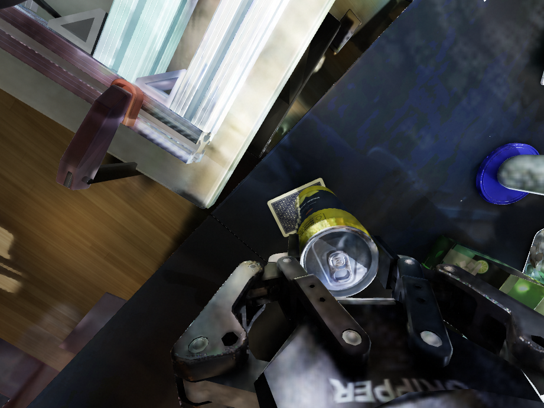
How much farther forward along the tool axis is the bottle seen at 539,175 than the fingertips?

~9.8 centimetres.

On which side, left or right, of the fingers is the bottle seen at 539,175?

Right.

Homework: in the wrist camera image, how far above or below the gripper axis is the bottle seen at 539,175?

Up by 4.0 centimetres.

